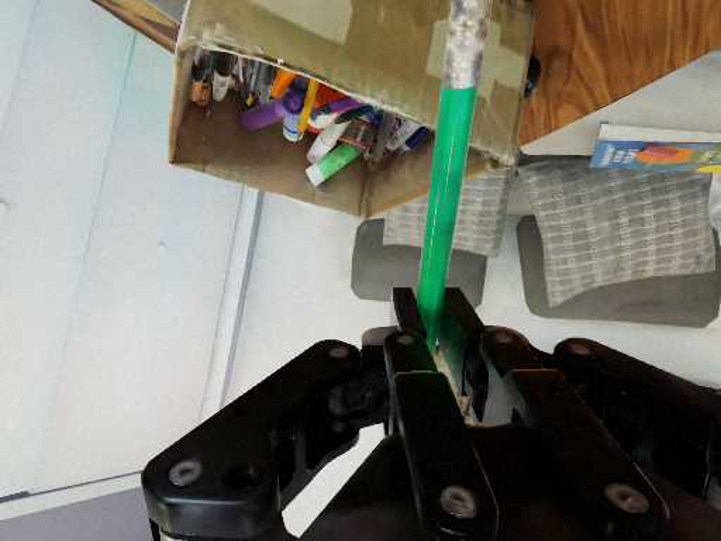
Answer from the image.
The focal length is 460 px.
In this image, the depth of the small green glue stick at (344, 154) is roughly 46.5 cm.
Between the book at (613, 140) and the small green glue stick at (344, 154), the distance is 63.3 cm.
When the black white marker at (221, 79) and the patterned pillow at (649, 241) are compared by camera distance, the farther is the patterned pillow.
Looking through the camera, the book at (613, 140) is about 85.6 cm away.
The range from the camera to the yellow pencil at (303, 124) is 38.7 cm.
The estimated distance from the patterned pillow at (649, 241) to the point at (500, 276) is 71.0 cm.
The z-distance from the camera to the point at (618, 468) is 7.6 cm.
